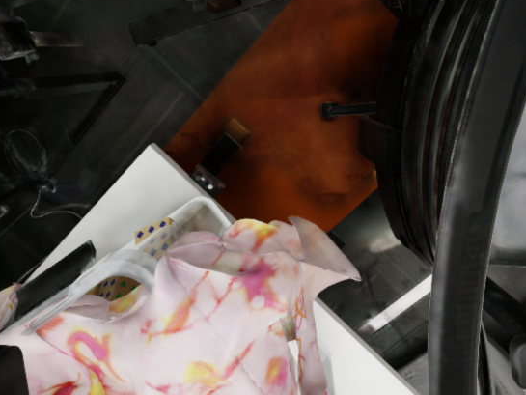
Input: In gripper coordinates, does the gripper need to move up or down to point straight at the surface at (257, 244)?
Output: down
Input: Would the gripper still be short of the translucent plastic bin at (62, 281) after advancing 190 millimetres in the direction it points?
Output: yep
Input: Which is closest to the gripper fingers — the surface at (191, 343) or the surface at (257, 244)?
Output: surface at (191, 343)
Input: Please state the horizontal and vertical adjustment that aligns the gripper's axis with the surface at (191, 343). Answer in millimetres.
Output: left 77, down 172
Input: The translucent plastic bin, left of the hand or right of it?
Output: left
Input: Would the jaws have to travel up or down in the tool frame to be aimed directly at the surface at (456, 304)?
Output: down
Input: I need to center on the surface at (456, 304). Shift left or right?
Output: right
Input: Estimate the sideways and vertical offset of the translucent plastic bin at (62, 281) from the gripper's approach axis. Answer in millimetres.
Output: left 235, down 148
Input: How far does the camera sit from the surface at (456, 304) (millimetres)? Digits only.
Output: 217
